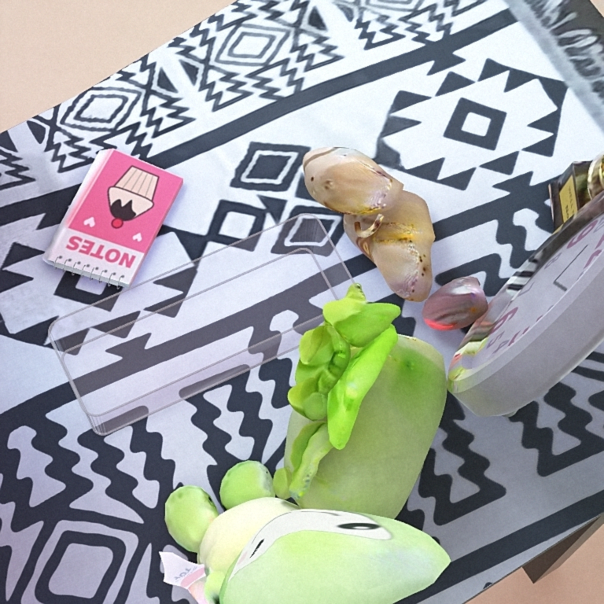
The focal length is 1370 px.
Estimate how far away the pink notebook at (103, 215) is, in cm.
132.4
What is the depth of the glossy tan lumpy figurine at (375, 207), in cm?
122.2
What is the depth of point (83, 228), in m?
1.260
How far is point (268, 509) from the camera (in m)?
1.105
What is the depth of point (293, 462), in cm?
107.1
